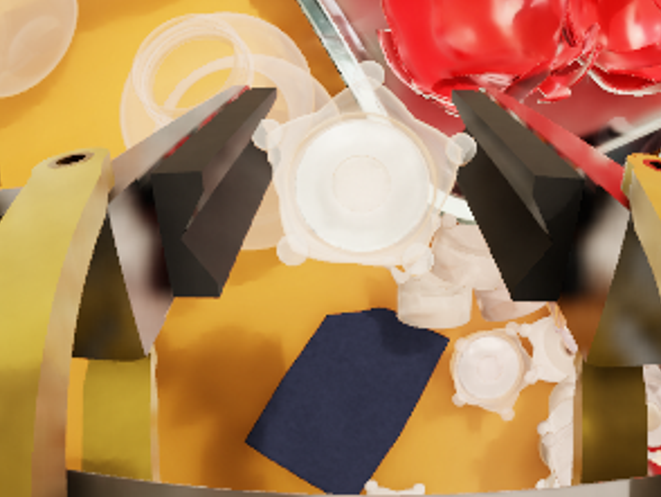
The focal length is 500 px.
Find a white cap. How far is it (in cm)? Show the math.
Location: (376, 190)
Opposite edges: (353, 262), (371, 60)
Apparent size = √((371 − 353)² + (262 − 60)²) = 203 px
Actual size ≈ 4.8 cm
Distance from the camera = focal length × actual size ÷ apparent size = 500 × 4.8 ÷ 203 = 11.8 cm
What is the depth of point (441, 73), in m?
0.24
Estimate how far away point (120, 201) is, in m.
0.06
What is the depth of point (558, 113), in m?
0.28
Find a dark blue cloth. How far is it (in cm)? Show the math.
Location: (365, 417)
Opposite edges: (294, 360), (404, 426)
Apparent size = √((404 − 294)² + (426 − 360)²) = 128 px
Actual size ≈ 7.2 cm
Distance from the camera = focal length × actual size ÷ apparent size = 500 × 7.2 ÷ 128 = 28.1 cm
